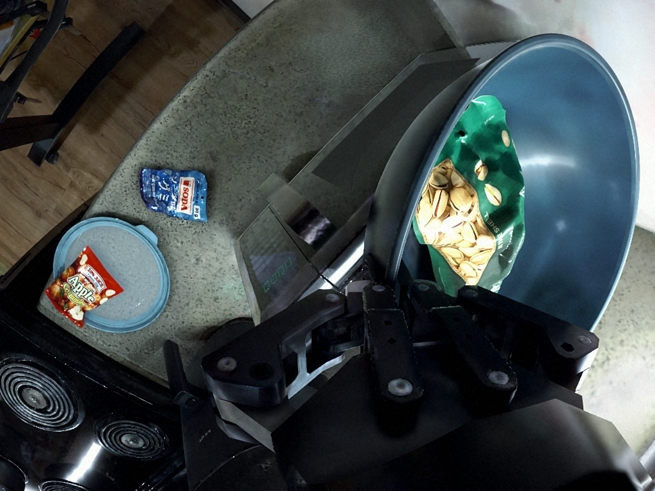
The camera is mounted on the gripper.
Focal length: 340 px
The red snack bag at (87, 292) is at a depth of 47.2 centimetres.
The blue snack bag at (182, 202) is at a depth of 50.0 centimetres.
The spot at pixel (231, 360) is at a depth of 8.4 centimetres.
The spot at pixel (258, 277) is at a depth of 38.1 centimetres.
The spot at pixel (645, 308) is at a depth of 34.0 centimetres.
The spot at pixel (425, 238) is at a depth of 21.3 centimetres.
